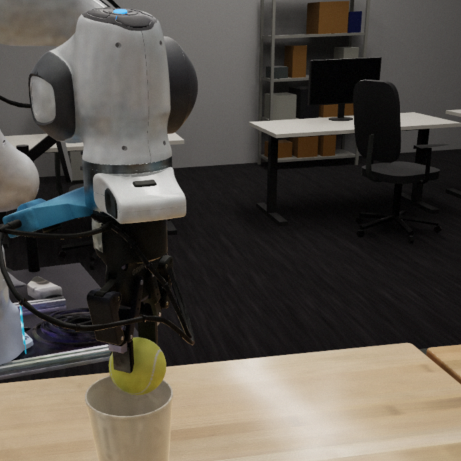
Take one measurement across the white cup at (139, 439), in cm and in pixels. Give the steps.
Actual span ~ 8.6 cm
Edges: (93, 436), (169, 441)
Span in pixels = sqrt((169 - 93)**2 + (441 - 436)**2) = 76 px
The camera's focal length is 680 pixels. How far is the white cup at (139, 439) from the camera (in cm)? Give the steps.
Distance = focal length * actual span / span in pixels = 680 * 8.6 / 76 = 76.9 cm
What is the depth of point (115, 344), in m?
0.683
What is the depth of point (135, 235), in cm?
65.9
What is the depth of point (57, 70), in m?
0.646
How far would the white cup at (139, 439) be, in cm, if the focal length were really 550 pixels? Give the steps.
Distance = focal length * actual span / span in pixels = 550 * 8.6 / 76 = 62.2 cm
